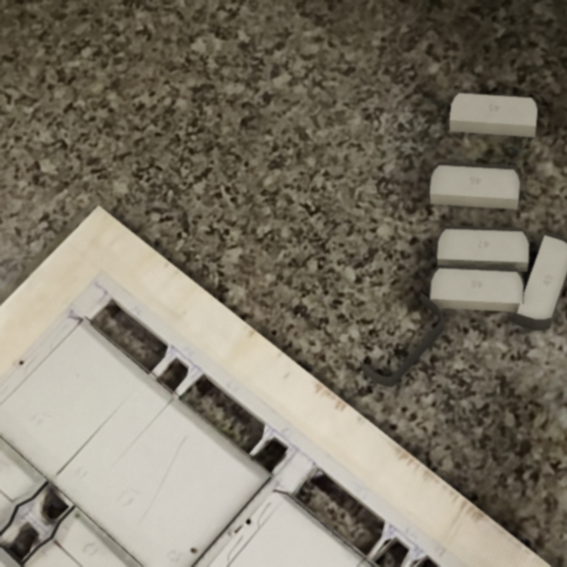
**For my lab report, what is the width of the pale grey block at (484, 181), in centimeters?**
Somewhere near 3.3 centimeters.

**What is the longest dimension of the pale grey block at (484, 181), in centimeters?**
That's around 6.9 centimeters.

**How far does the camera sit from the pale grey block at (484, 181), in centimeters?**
89.7 centimeters.

